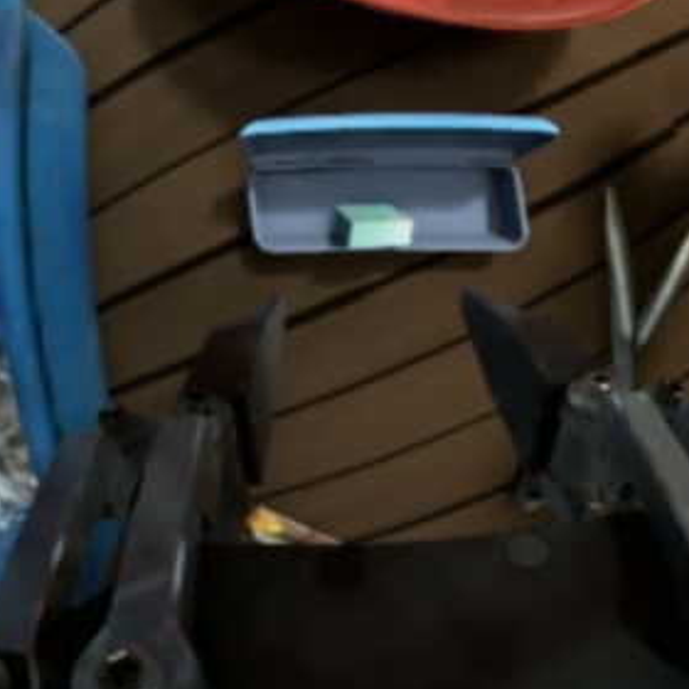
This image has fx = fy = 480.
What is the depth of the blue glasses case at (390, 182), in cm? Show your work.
Actual size ≈ 15.8 cm
Edge pixels: (246, 184), (519, 181)
Apparent size = √((519 - 246)² + (184 - 181)²) = 273 px
Distance from the camera = focal length × actual size / apparent size = 480 × 15.8 / 273 = 27.8 cm
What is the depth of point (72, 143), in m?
0.236
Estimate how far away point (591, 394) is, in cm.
6.7
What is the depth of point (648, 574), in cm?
3.7
